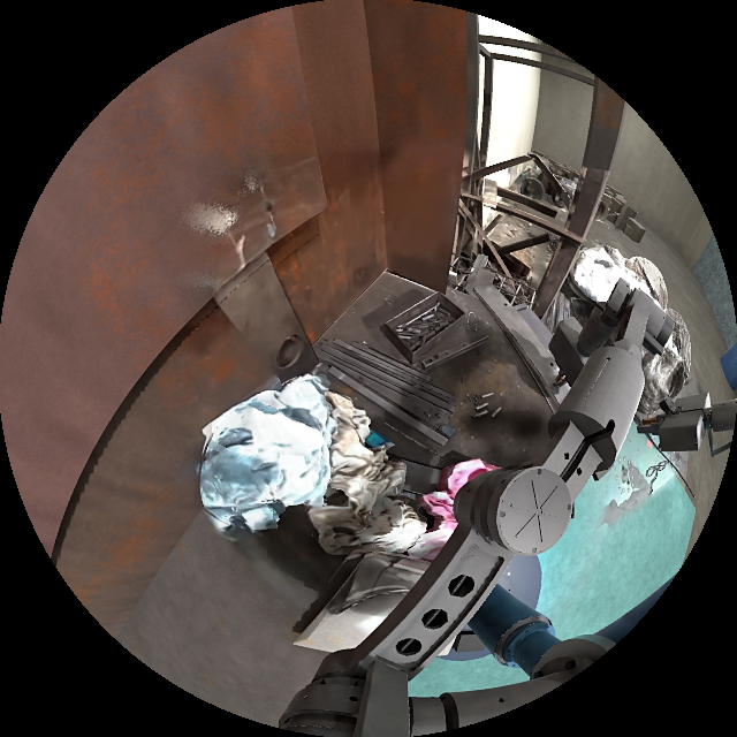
Of the point at 365,179 and the beige cloth at 369,525, the one nearer the lens is the beige cloth at 369,525.
The range offset of the grey tool tray at 397,344 beyond the light blue cloth at 242,462 is 16.8 centimetres.
In this image, the depth of the long grey steel plate at 542,366 is roughly 50.2 centimetres.
From the viewpoint of this photo, the point at 480,418 is 47.6 centimetres away.
In camera coordinates, the point at 258,261 has a depth of 31.2 centimetres.
